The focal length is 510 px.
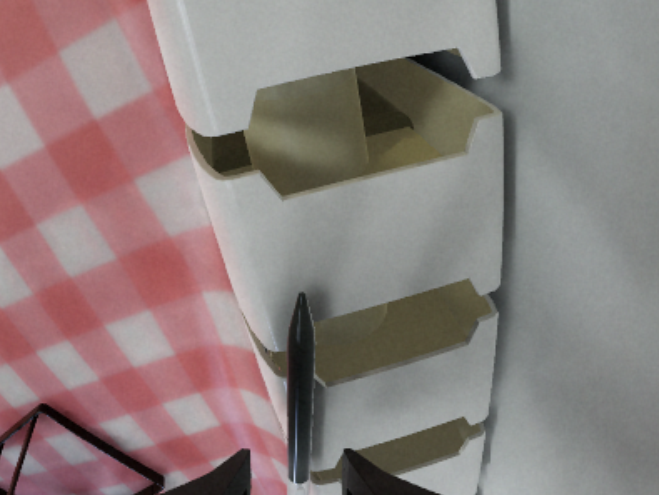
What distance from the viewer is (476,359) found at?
0.173m

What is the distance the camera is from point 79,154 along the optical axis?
222 millimetres

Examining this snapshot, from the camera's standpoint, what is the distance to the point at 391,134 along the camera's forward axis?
0.198 metres

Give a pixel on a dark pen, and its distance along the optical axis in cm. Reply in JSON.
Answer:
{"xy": [297, 385], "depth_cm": 14.7}

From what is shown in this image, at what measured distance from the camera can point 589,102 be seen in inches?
3.94

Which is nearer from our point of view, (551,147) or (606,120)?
(606,120)

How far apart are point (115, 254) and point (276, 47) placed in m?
0.187

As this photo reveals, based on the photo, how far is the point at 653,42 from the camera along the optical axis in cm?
7.4

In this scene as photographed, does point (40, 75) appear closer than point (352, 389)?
No

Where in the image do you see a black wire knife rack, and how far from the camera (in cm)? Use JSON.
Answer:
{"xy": [157, 479], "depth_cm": 34.8}

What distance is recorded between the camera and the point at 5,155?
21.3 centimetres

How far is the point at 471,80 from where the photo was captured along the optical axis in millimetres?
157

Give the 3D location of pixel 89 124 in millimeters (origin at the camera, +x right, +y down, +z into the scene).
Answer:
(-113, -58, 216)

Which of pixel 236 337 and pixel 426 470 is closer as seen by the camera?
pixel 426 470

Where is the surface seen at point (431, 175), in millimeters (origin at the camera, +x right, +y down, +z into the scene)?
(27, -18, 130)

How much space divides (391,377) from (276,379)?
3.8 centimetres

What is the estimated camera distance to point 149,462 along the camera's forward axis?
1.135ft

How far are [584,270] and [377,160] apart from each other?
8.5cm

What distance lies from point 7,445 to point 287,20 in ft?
1.236
